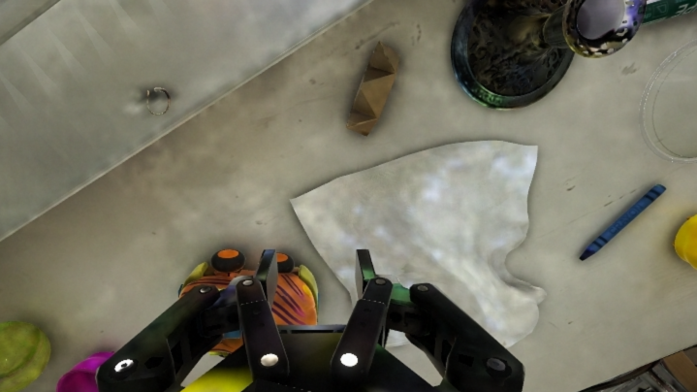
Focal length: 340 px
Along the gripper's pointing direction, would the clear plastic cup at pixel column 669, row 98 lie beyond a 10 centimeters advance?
No.
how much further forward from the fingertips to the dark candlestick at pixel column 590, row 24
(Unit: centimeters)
Around 3.0 centimeters to go.
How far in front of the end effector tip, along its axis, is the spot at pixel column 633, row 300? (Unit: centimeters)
Still 8.8 centimeters.
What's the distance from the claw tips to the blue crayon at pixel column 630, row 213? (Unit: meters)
It's 0.276 meters.
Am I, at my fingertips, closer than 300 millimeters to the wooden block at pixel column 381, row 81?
Yes.
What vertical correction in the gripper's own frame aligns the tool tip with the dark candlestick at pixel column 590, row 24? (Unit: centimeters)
Go 13.5 centimeters up.
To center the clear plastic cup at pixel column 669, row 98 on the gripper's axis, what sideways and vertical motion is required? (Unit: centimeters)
It's 26.0 centimeters right and 9.5 centimeters up in the gripper's frame.
